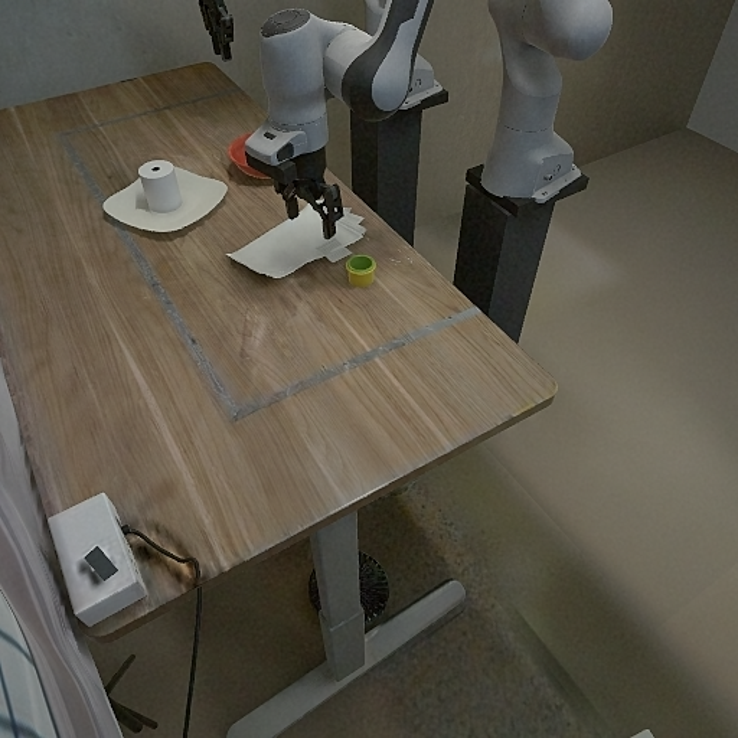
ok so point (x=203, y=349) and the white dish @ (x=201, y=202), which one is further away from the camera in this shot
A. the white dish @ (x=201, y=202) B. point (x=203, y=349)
A
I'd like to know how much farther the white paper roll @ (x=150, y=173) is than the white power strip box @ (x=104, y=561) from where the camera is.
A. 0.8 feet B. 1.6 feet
B
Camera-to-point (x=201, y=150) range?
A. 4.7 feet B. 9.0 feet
A
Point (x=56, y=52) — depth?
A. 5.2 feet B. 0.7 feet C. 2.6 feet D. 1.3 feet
A
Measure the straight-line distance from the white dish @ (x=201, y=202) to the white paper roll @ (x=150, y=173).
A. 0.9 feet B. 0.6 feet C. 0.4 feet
C
